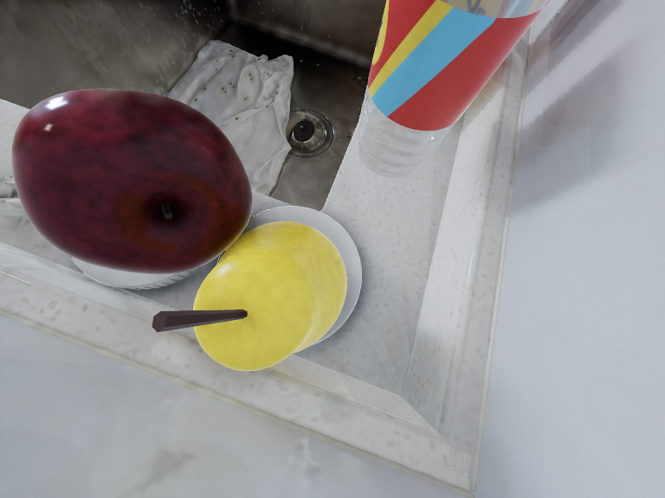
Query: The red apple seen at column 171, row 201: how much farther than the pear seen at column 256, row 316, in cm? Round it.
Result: ~3 cm
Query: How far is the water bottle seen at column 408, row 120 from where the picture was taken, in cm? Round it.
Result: ~11 cm
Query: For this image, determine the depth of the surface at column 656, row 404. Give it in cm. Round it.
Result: ~5 cm
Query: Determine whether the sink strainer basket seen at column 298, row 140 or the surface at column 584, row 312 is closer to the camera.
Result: The surface at column 584, row 312
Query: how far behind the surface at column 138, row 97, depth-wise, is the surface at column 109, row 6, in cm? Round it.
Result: ~24 cm
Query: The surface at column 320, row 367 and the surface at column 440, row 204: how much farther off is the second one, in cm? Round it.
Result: ~4 cm
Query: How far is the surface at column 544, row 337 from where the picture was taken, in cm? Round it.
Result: ~8 cm
